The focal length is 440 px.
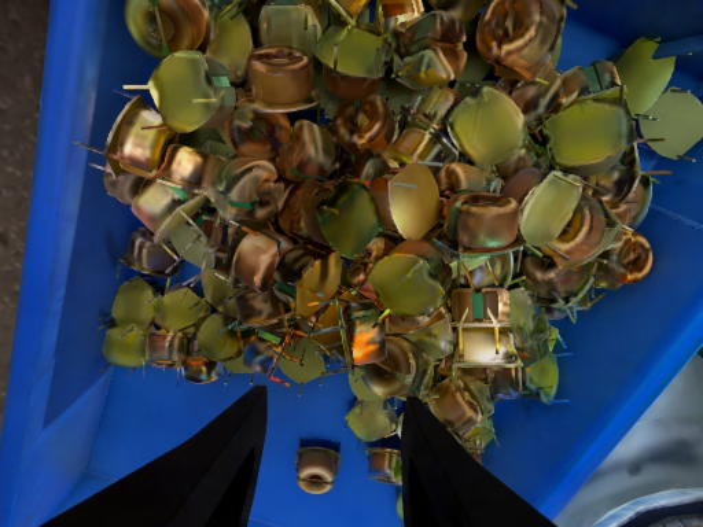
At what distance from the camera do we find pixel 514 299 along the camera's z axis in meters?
0.226

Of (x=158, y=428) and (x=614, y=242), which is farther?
(x=158, y=428)

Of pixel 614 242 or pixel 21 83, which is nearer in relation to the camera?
pixel 614 242

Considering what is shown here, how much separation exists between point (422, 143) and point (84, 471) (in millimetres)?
345

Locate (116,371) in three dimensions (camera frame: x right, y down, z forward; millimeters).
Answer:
(-160, 73, 301)

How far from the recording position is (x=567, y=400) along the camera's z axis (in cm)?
23.3

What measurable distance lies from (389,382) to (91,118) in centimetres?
16.3

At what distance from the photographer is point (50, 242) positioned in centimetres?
18.2

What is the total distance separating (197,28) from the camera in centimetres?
16.4

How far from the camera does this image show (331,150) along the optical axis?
0.192 metres

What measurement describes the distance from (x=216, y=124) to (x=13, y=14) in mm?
1022

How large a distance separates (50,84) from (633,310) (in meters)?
0.271

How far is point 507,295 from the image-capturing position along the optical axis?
0.203 metres

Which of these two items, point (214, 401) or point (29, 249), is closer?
point (29, 249)

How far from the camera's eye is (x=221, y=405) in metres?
0.310

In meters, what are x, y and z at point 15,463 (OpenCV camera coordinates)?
(-0.175, 0.104, 0.230)

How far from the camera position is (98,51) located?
0.532 feet
